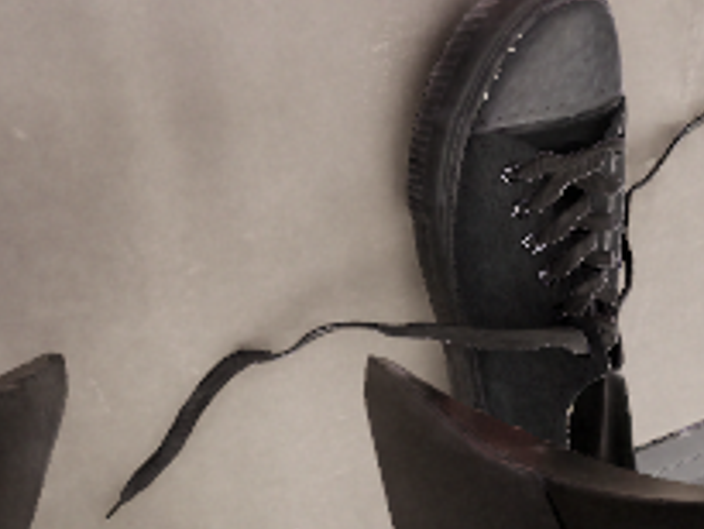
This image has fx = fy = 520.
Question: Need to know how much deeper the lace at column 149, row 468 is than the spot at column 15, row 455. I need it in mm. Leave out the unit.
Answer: 152

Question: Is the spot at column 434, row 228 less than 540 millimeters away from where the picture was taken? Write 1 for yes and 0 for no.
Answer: 1

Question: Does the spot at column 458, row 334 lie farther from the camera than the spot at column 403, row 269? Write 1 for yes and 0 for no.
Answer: 0

